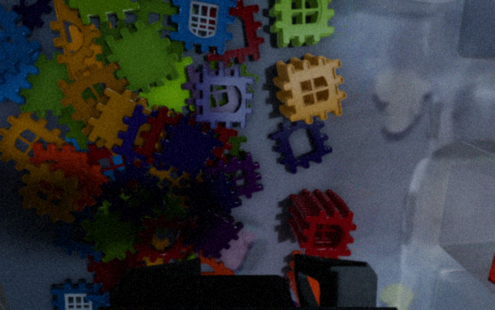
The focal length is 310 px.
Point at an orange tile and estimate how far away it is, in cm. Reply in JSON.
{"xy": [76, 162], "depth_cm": 27.9}
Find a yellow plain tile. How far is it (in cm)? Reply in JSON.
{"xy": [102, 126], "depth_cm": 26.3}
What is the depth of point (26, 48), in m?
0.253
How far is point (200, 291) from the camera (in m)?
0.120
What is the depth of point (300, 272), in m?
0.189
